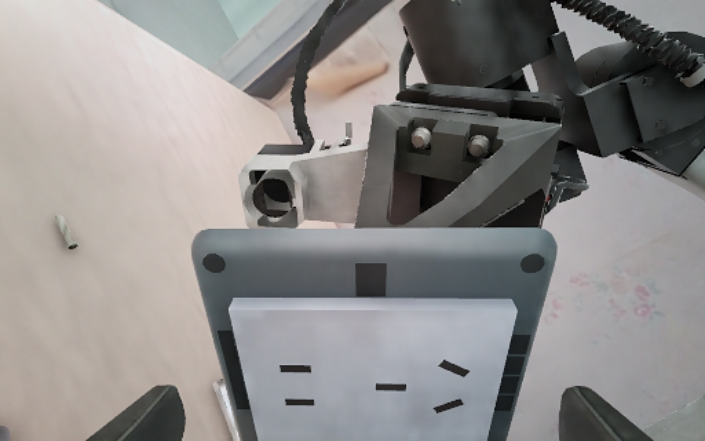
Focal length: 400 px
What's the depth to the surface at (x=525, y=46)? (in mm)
216
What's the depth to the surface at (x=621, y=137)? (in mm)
203
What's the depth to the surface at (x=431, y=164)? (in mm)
147
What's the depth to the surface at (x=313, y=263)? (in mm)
88
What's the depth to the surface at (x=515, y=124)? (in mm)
135
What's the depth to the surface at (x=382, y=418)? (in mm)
107
